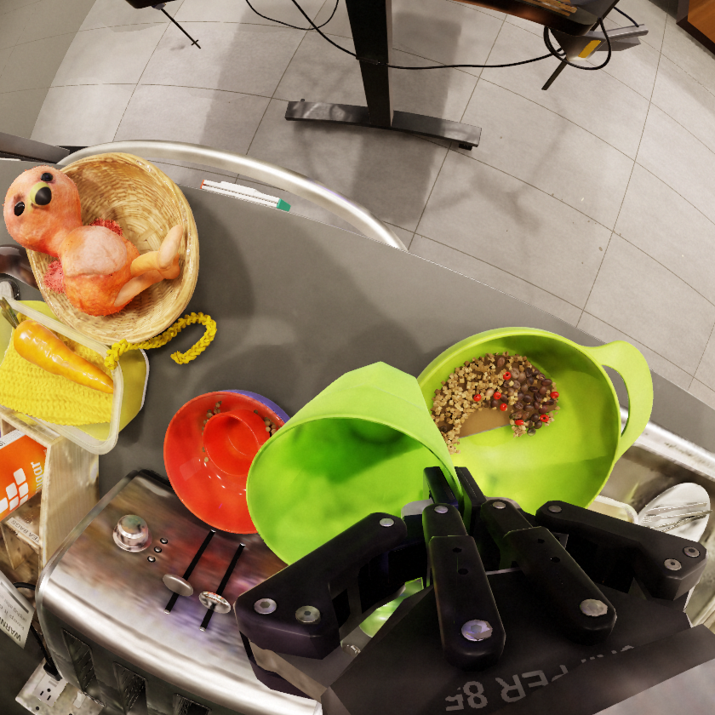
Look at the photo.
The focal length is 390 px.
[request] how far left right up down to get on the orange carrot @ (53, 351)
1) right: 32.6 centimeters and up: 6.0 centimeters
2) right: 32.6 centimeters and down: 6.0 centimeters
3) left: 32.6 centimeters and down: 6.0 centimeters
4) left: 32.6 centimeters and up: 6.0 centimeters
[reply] 4)
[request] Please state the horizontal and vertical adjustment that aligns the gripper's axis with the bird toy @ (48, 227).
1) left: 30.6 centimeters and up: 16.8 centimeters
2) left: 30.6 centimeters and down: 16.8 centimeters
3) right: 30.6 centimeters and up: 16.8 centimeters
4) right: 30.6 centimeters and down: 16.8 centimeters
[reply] 1)
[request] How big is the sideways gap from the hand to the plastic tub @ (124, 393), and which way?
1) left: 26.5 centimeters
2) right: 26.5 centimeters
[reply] 1)
